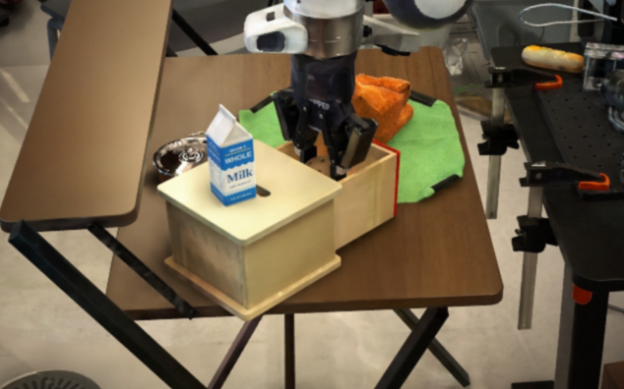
How far is the wooden box at pixel (249, 266) from where the picture was taken?
[A] 2.22 meters
[B] 1.30 meters
Answer: [B] 1.30 meters
Does the toy loaf at pixel (538, 56) fall at a range of less than 0.9 meters from the camera?
[A] Yes
[B] No
Answer: [B] No
What's the range from the camera to the blue white milk carton at pixel (240, 162)?
[A] 2.17 meters
[B] 1.29 meters
Answer: [B] 1.29 meters
How far does point (103, 184) lie from the point of view of this shot?
[A] 2.35 meters
[B] 0.76 meters
[C] 0.43 meters
[D] 1.33 meters
Answer: [D] 1.33 meters
Tell me the distance from the viewpoint to point (510, 246).
[A] 3.73 meters
[B] 5.28 meters
[C] 2.64 meters
Answer: [C] 2.64 meters
Estimate the distance from the camera to point (125, 323).
[A] 1.33 meters
[B] 2.75 meters
Answer: [A] 1.33 meters
What distance is point (378, 248) from the camera at?
[A] 0.90 meters
[B] 1.43 meters
Answer: [B] 1.43 meters
From this vantage point, how far off is point (390, 234)?
[A] 1.45 meters
[B] 5.39 meters
[C] 2.80 meters
[D] 0.76 meters
Answer: [A] 1.45 meters
